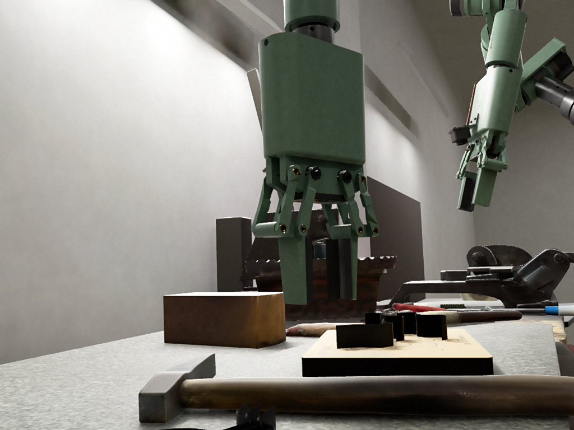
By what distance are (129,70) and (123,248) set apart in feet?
1.069

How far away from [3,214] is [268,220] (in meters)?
0.529

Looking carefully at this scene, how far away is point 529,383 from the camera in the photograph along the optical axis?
344 millimetres

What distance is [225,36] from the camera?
131.1 centimetres

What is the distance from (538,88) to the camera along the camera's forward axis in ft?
3.455

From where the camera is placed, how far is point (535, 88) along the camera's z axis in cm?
106.2

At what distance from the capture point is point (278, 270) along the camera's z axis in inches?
33.12

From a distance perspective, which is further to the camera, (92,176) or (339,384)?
(92,176)

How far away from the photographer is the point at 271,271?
0.840 metres

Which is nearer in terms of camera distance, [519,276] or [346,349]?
[346,349]

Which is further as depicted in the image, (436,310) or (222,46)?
(222,46)

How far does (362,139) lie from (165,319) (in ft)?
1.403

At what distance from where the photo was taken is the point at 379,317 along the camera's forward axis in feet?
2.048

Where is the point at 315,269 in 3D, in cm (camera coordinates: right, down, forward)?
(4.5, 8.6, 84.6)

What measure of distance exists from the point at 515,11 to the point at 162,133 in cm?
65.6

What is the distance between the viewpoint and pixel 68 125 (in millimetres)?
840

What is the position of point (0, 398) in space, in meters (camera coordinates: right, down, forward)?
(-0.237, 0.152, 0.446)
